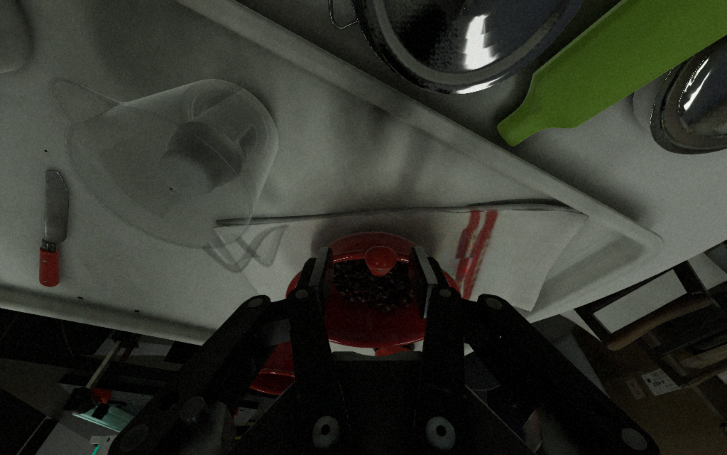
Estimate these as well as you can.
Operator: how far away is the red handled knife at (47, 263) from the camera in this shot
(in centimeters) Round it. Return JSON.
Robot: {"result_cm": 29}
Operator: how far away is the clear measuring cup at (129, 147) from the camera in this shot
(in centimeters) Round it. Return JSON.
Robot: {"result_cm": 14}
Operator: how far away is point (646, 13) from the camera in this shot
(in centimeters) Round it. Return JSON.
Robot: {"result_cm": 12}
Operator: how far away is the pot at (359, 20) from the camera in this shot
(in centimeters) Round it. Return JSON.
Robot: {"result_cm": 12}
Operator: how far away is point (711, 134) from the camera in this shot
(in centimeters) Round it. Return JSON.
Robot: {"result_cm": 16}
